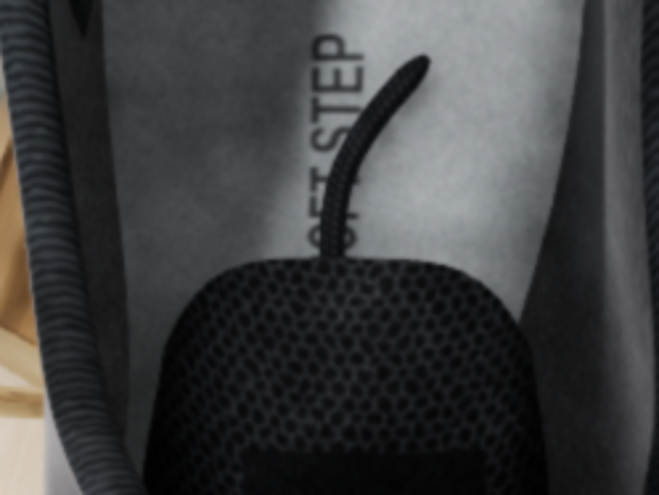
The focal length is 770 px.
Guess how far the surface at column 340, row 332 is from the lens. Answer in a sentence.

As far as I can tell, the surface at column 340, row 332 is 9.0 cm from the camera.

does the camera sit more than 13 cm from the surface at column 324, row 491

nope

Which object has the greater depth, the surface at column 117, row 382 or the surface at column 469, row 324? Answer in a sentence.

Of the two, the surface at column 117, row 382 and the surface at column 469, row 324, the farther is the surface at column 117, row 382.

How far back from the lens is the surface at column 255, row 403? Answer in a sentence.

The z-distance from the camera to the surface at column 255, row 403 is 8.9 cm.

